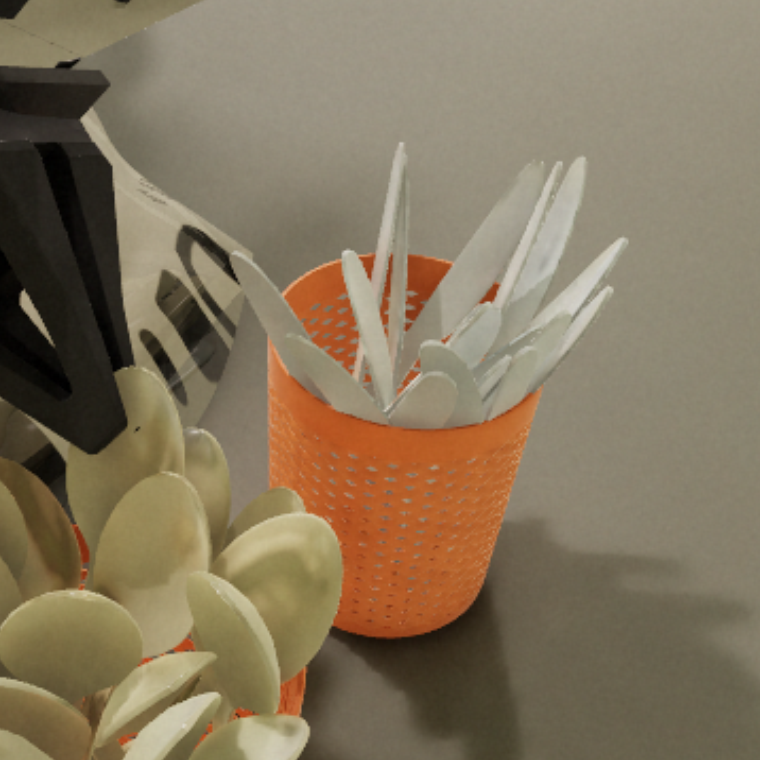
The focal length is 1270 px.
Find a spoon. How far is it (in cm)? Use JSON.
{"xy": [143, 697], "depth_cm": 26.9}
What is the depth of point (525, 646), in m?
0.451
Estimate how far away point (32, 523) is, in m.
0.333
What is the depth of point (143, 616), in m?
0.327
